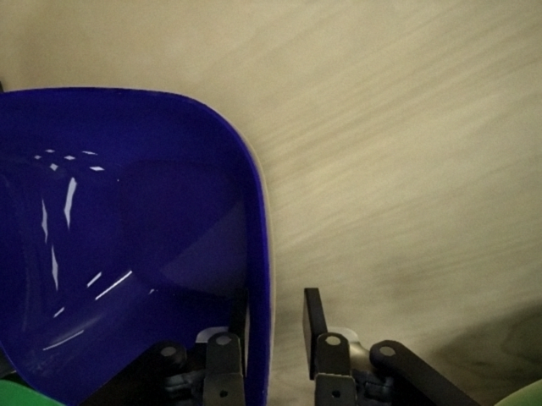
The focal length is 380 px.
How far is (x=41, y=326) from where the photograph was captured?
0.274 meters

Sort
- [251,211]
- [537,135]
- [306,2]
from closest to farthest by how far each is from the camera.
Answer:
[537,135] → [306,2] → [251,211]

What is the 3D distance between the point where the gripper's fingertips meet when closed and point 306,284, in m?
0.077

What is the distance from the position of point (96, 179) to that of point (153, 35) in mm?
109

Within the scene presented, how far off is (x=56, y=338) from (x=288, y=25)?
265 mm

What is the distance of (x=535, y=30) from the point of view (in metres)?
0.183

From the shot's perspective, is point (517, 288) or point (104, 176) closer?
point (517, 288)

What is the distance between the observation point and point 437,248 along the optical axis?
0.224m

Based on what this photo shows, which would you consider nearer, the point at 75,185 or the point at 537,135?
the point at 537,135

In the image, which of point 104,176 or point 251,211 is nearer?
point 251,211

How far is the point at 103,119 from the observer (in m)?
0.231

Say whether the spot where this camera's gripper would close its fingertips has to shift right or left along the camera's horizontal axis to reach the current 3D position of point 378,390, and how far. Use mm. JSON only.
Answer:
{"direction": "right", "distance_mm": 35}

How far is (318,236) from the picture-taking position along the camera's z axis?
0.814ft

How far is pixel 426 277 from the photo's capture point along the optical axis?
0.231 meters

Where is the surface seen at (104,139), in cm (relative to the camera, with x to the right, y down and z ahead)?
(-11.2, -4.2, 25.8)

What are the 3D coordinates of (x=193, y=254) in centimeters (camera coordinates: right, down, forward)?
(-5.7, 3.7, 28.0)

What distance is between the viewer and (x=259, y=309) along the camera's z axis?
245mm

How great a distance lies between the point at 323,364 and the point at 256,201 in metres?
0.120

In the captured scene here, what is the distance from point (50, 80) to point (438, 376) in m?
0.314

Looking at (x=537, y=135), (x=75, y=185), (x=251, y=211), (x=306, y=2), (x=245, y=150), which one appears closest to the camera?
(x=245, y=150)

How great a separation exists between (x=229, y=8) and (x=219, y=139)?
0.081 m

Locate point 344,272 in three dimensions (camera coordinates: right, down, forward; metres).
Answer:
(0.047, 0.045, 0.249)

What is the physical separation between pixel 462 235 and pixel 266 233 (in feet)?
0.403

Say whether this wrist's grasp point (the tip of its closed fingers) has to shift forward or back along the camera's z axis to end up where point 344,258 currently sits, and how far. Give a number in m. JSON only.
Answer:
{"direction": "forward", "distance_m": 0.060}

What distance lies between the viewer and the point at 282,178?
0.808ft

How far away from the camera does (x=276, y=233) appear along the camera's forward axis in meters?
0.258

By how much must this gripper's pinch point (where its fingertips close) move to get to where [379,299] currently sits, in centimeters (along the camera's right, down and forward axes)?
(6.7, 1.1, 5.8)
